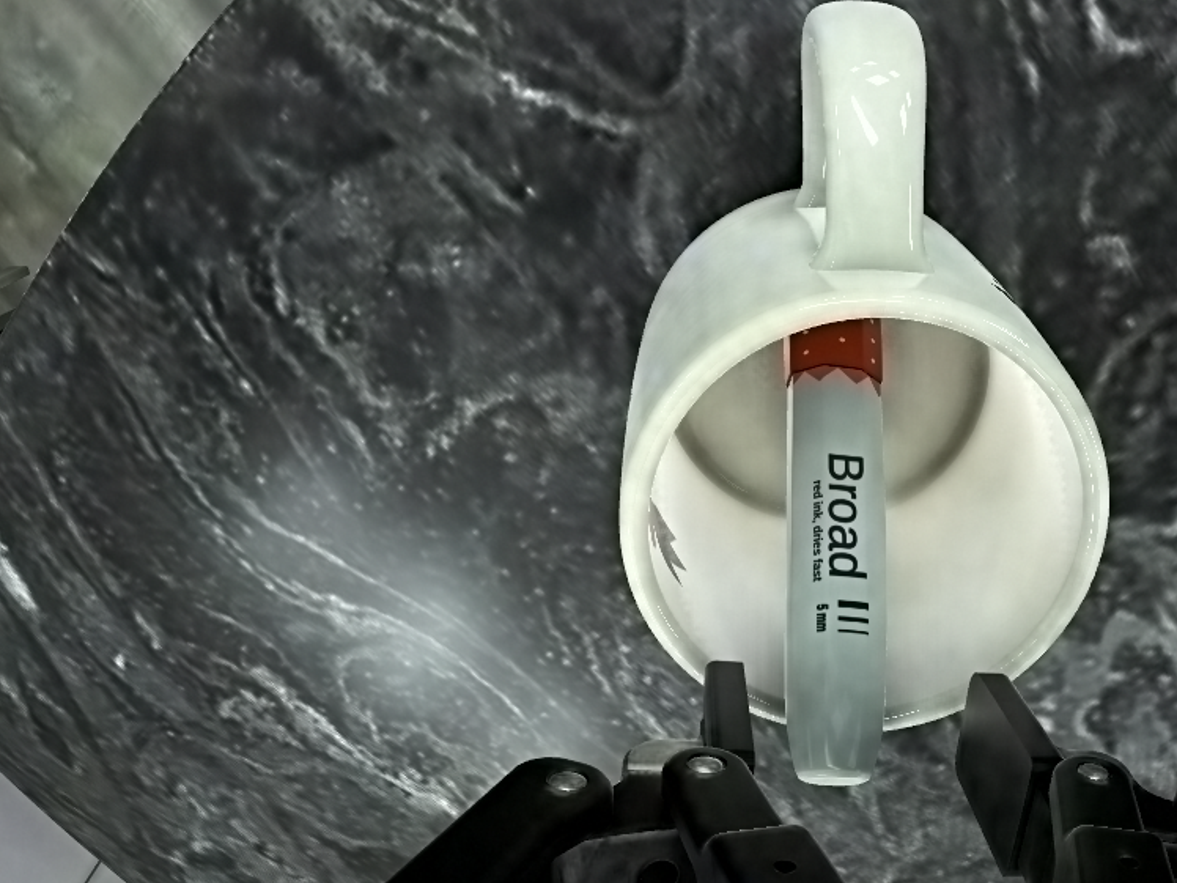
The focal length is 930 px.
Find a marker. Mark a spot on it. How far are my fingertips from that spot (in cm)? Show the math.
Where the fingertips would meet: at (853, 710), depth: about 16.9 cm
Marker: at (820, 465), depth: about 18.7 cm
Ahead = object depth - fingertip depth = 18.7 - 16.9 = 1.8 cm
Right of the fingertips: about -0.4 cm
Down from the fingertips: about -4.7 cm
Straight-line distance = sqrt(ahead^2 + right^2 + down^2) = sqrt(1.8^2 + (-0.4)^2 + (-4.7)^2) = 5.0 cm
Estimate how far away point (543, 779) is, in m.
0.115
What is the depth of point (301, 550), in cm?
28.7
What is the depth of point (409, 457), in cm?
27.0
